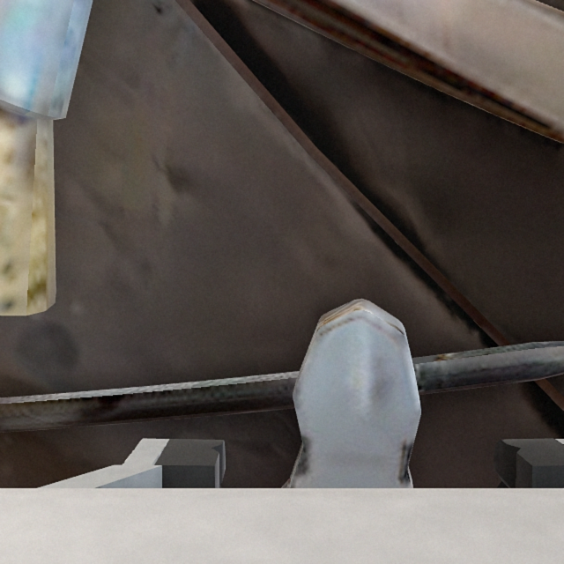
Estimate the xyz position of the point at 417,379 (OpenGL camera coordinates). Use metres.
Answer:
(0.029, -0.021, -0.134)

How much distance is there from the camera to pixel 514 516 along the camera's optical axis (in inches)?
2.17

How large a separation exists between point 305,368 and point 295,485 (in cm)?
2.7

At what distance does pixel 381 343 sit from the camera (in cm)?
12.1

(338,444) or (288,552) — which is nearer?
(288,552)

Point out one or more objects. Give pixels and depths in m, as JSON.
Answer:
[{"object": "dark metal punch", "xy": [101, 401], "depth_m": 0.143}]

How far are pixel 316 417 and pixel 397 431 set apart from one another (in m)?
0.016

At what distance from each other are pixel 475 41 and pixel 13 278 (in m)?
0.095

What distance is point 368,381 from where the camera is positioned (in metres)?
0.124

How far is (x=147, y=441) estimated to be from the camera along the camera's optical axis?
0.108m

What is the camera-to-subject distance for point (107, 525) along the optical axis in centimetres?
5.3

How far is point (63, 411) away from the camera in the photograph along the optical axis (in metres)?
0.143

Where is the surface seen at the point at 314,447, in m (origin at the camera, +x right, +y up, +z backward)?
(0.007, -0.034, -0.130)

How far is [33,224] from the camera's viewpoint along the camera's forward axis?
0.106 metres

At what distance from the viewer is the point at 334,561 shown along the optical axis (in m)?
0.047

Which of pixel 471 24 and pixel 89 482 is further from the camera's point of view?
pixel 471 24

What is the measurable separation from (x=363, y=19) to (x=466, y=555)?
0.336 feet

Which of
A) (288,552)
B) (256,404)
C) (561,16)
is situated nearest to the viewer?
(288,552)
